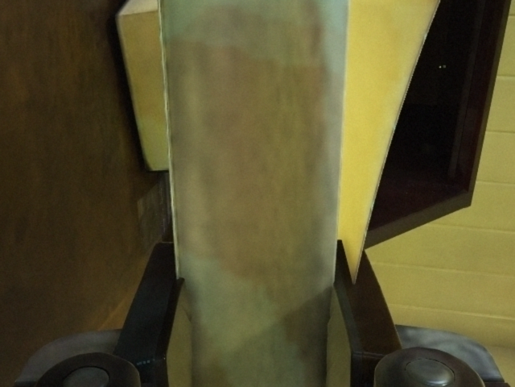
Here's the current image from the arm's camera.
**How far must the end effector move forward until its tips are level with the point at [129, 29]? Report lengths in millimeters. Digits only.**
235

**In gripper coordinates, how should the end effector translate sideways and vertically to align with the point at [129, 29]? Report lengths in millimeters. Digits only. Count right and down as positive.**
-68, -30

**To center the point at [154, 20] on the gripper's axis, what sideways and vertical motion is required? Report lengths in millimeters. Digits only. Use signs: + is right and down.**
-54, -35

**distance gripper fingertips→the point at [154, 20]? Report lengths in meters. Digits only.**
0.24

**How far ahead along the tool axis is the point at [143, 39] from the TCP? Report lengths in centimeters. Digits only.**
24

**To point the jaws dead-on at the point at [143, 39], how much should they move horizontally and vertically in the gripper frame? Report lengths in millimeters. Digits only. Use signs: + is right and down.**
-61, -25

